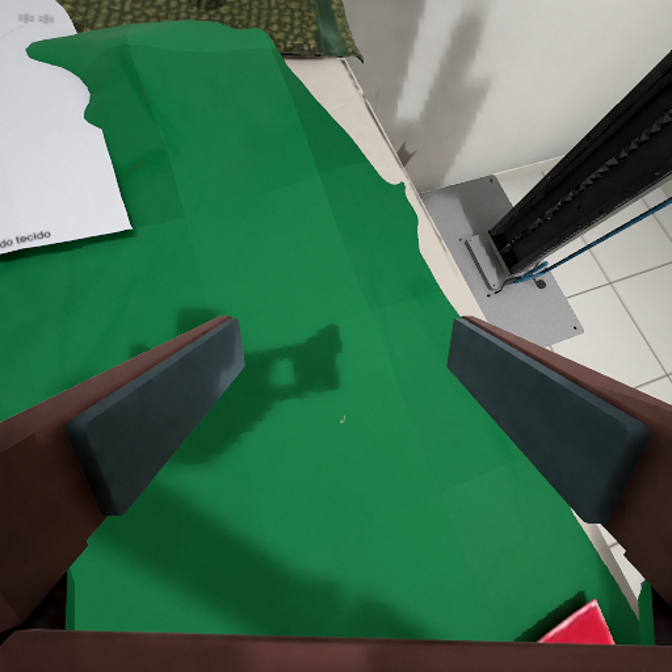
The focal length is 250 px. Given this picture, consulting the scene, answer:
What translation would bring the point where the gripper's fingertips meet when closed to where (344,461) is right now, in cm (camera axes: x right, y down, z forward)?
(0.3, 9.3, 7.8)

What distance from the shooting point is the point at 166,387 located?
54mm

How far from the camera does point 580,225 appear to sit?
0.494 m

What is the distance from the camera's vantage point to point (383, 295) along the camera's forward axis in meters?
0.214

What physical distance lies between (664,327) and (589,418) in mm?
1867

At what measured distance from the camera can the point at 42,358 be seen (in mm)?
184

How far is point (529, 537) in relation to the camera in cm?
18.1

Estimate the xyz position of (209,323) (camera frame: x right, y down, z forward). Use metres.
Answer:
(-0.041, -0.004, 0.083)

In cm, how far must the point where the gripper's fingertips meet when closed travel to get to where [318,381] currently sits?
9.7

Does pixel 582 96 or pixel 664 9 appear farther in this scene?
pixel 582 96

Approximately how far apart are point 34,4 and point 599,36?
4.408ft

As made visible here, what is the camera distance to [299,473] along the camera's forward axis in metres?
0.182

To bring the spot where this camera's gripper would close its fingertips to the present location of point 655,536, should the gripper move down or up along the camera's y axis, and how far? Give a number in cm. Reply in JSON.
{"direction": "down", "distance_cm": 2.9}

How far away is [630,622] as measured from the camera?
172 mm

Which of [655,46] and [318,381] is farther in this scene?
[655,46]

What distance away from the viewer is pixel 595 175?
453mm

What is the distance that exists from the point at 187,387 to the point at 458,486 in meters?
0.203

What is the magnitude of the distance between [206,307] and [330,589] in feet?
0.716

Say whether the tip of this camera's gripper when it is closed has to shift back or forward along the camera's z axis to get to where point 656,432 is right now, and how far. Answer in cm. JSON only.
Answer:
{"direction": "back", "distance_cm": 7.3}

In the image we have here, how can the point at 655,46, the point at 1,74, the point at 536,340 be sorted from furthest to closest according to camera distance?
the point at 655,46, the point at 536,340, the point at 1,74

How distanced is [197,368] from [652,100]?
711mm

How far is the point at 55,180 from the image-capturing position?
0.660 feet

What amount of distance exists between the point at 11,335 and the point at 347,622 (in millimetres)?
307

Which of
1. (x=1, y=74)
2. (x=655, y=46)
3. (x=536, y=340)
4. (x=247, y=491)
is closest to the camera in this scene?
(x=247, y=491)

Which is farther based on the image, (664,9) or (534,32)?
(664,9)

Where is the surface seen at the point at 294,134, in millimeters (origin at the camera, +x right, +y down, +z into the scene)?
(-38, -185, 233)

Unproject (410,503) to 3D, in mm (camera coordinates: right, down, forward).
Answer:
(53, 120, 182)
